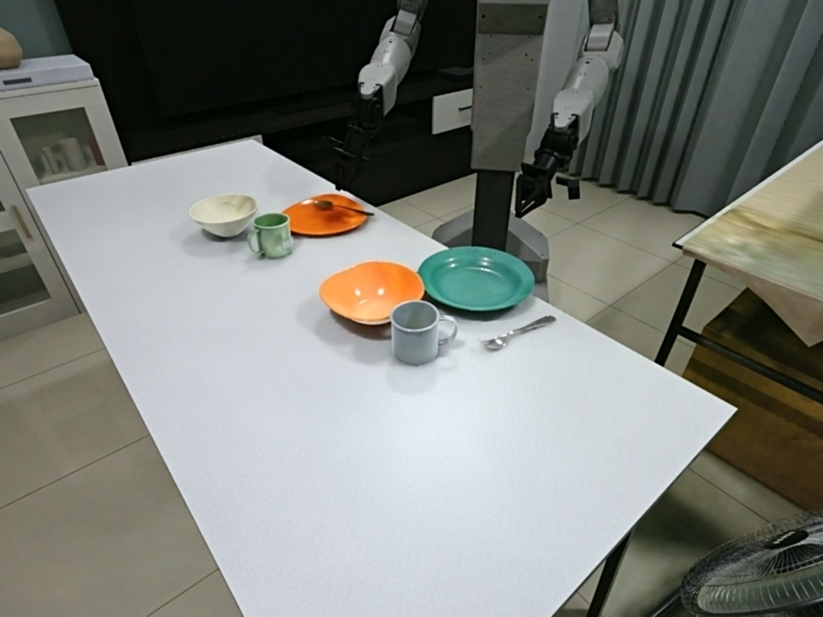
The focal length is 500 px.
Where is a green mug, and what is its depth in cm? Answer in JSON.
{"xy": [274, 241], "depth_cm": 116.5}
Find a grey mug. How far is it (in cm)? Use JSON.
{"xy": [415, 324], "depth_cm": 93.3}
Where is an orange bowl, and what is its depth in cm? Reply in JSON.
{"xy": [351, 288], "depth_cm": 103.8}
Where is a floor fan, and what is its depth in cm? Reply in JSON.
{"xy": [797, 573], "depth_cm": 95.4}
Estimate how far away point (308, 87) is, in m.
2.73
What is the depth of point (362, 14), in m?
2.74
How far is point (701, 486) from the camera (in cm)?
154.3
